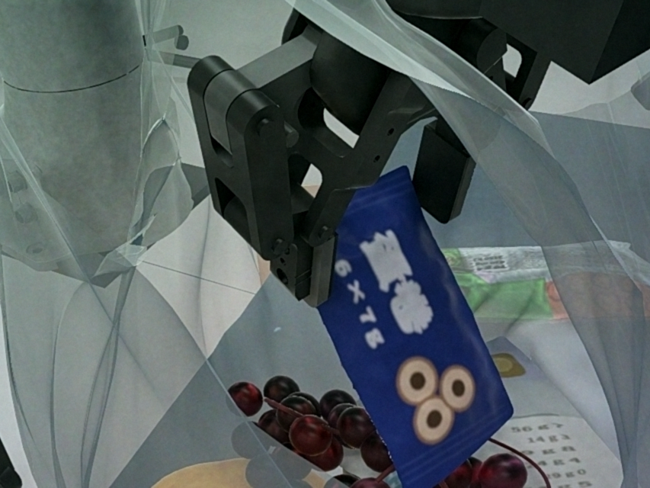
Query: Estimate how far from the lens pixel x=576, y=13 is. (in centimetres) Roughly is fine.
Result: Maybe 12 cm.
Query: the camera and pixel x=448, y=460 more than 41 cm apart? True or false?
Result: False
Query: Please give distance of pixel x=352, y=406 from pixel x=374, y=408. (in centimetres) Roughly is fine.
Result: My estimate is 8 cm.
